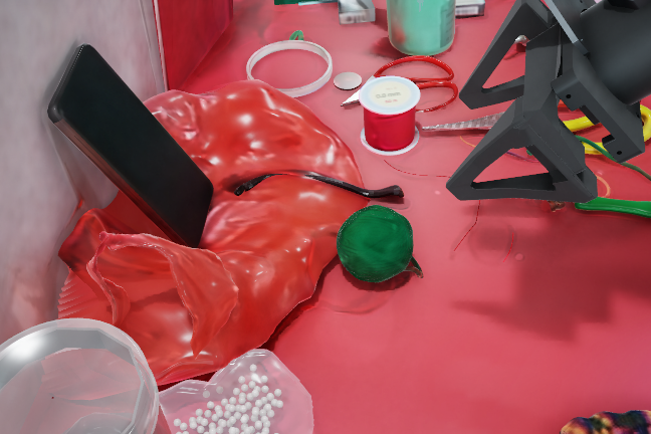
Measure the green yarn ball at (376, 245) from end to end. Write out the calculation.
Real size ≈ 5.5 cm
Opposite edges: (338, 255), (412, 237)
Size in the image = √((412 - 338)² + (255 - 237)²) = 76 px
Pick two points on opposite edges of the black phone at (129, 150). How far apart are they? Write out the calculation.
Real size ≈ 16.2 cm
Opposite edges: (63, 73), (202, 233)
Size in the image = √((202 - 63)² + (233 - 73)²) = 212 px
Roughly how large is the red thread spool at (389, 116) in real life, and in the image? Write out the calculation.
Real size ≈ 6.8 cm
Opposite edges: (389, 76), (389, 155)
Size in the image = 155 - 76 = 79 px
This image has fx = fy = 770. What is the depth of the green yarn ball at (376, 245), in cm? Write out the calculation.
Distance = focal length × real size / size in the image = 770 × 5.5 / 76 = 55.7 cm
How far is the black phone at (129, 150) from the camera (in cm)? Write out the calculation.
Distance = focal length × real size / size in the image = 770 × 16.2 / 212 = 58.8 cm
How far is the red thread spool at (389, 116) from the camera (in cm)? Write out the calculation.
Distance = focal length × real size / size in the image = 770 × 6.8 / 79 = 66.3 cm
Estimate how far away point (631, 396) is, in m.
0.493
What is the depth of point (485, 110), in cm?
69.9
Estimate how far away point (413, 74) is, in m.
0.742
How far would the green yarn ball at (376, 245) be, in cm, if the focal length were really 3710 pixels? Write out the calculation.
Distance = focal length × real size / size in the image = 3710 × 5.5 / 76 = 268.5 cm
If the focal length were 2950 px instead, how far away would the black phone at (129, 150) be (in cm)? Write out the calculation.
Distance = focal length × real size / size in the image = 2950 × 16.2 / 212 = 225.4 cm
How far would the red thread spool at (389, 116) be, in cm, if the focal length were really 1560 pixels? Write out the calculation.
Distance = focal length × real size / size in the image = 1560 × 6.8 / 79 = 134.3 cm
